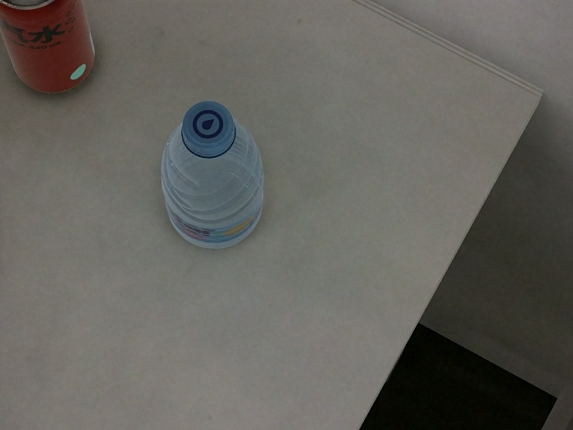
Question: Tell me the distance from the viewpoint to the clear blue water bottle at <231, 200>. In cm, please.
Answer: 105.6 cm.

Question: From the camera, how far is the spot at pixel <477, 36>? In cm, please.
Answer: 116.0 cm.

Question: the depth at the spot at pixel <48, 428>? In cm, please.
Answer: 110.9 cm.

